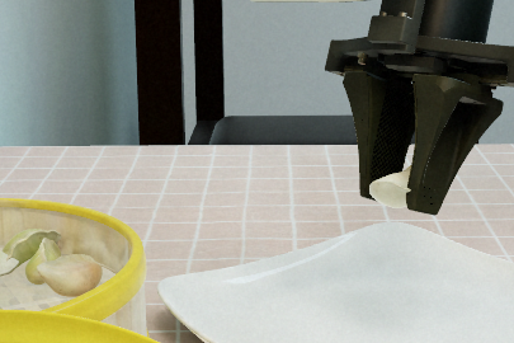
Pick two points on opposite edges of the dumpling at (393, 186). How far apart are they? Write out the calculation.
Physical span ≈ 2.1 cm
Endpoints: (369, 186), (407, 186)
Span in pixels = 407 − 369 = 38 px
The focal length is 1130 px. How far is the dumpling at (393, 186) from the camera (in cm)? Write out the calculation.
Distance = focal length × physical span / span in pixels = 1130 × 2.1 / 38 = 62.4 cm
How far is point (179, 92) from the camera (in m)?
1.904
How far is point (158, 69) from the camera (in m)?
1.897
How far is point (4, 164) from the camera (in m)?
1.145
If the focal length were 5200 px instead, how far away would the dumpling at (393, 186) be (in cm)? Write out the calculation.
Distance = focal length × physical span / span in pixels = 5200 × 2.1 / 38 = 287.4 cm
